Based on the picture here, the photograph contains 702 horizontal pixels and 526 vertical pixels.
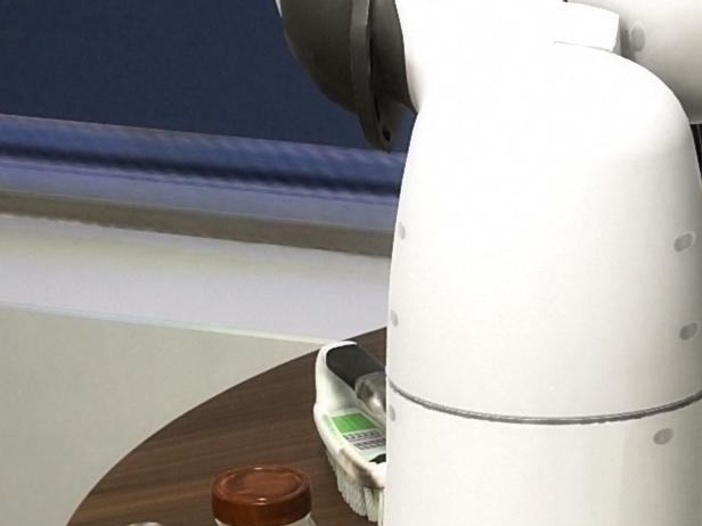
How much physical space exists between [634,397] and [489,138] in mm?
96

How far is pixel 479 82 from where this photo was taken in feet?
5.093

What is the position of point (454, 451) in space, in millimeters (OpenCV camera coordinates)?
(33, 61, 1556)

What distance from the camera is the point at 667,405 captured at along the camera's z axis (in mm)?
1554

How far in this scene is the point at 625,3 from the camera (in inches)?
62.44

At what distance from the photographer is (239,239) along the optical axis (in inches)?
128.80

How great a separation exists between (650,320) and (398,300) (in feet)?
0.280

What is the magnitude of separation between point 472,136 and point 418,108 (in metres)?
0.065

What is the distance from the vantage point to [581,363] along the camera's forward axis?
1538 mm

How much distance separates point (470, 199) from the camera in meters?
1.539

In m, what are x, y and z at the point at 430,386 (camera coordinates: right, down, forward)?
(0.026, 0.040, 1.558)

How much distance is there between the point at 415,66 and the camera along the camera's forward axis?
159.6 cm

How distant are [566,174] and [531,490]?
104mm

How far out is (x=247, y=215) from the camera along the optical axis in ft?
10.714

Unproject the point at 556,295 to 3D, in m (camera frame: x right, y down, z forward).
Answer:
(0.066, 0.010, 1.533)

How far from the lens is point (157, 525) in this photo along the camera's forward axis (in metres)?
2.287
